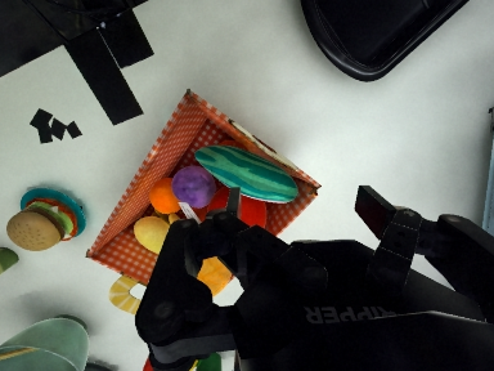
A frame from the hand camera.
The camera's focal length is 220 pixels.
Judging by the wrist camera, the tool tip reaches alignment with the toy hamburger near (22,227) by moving down.
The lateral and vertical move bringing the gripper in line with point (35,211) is 13.9 inches left and 3.6 inches down.
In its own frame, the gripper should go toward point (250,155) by 1.5 inches left and 0.2 inches up.
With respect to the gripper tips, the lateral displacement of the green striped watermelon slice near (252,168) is 1.3 inches left.
